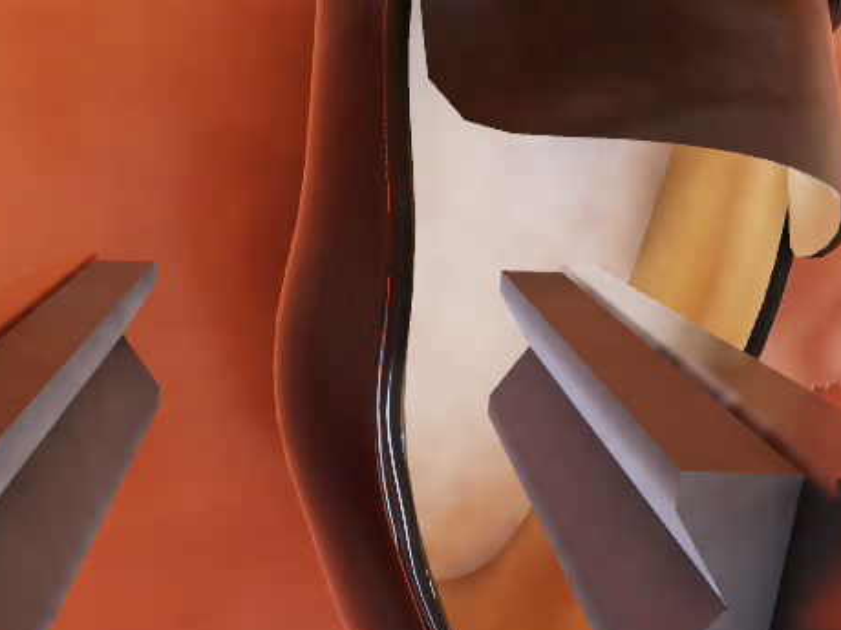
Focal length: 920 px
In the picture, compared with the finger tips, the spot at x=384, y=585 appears lower.
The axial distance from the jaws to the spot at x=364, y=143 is 0.01m.
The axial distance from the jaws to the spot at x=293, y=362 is 0.02m.
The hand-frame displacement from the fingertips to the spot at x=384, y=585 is 0.01m right, 0.04m down and 0.01m forward.
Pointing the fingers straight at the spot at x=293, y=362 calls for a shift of 0.00m left and 0.01m down.
